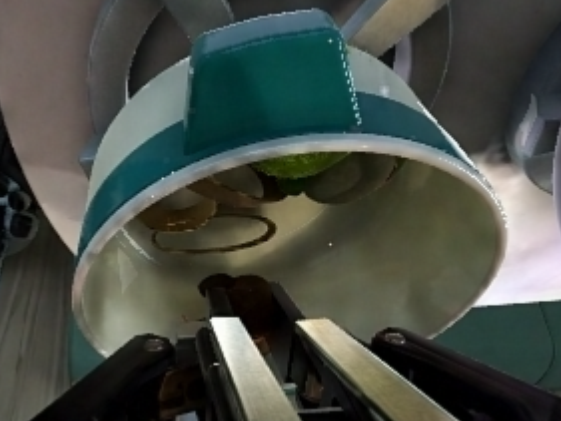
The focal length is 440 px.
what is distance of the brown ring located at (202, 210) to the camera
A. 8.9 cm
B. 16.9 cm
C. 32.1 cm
B

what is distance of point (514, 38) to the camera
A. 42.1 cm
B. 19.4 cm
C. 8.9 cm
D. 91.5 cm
B

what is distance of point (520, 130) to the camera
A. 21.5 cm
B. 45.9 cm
A

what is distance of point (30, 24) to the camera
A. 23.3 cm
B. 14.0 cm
B

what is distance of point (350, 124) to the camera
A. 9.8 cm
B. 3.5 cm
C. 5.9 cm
A

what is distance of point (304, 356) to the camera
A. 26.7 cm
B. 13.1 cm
B

